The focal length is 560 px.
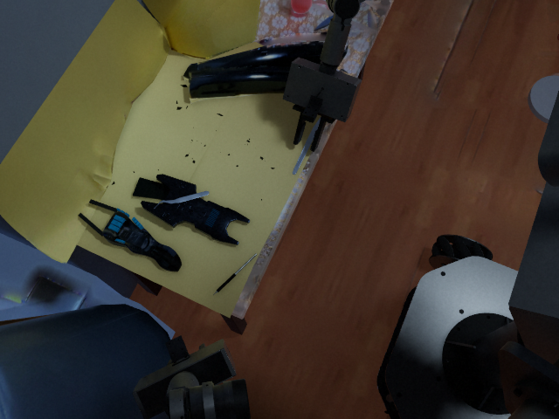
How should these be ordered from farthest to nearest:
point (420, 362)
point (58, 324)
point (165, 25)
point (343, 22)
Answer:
1. point (420, 362)
2. point (165, 25)
3. point (58, 324)
4. point (343, 22)

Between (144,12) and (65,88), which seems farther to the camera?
(144,12)

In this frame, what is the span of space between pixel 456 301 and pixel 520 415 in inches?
35.85

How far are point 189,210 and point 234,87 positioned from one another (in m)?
0.315

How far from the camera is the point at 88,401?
1.094 m

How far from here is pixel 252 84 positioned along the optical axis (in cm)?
127.5

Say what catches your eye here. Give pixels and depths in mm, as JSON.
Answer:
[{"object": "yellow backdrop sheet", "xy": [125, 42], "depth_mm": 1220}, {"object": "silver straight tweezers", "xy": [297, 165], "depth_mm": 1226}]

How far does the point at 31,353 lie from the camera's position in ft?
3.662

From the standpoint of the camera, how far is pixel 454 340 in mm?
1432

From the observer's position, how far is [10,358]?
1102mm

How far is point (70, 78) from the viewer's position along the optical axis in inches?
43.12

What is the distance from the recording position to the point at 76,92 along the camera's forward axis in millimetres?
1127

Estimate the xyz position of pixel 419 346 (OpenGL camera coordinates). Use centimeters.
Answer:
(36.3, -35.4, -143.9)

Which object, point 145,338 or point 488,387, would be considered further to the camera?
point 488,387

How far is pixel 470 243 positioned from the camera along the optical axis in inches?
66.46

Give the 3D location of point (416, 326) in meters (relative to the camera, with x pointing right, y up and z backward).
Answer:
(0.359, -0.306, -1.458)

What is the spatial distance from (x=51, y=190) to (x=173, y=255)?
28.8 centimetres

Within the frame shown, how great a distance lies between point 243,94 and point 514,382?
0.880 metres
